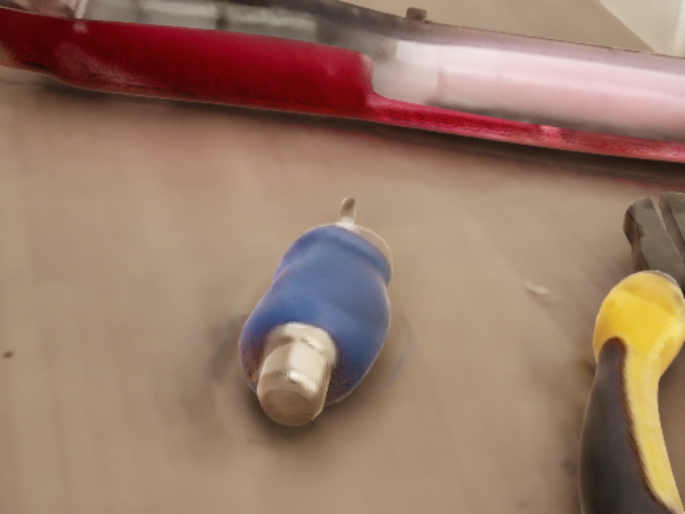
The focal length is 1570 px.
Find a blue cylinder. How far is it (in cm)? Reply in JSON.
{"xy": [297, 339], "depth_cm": 31.8}
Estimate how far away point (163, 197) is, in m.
0.417
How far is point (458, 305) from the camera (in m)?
0.380
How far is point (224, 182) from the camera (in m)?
0.429
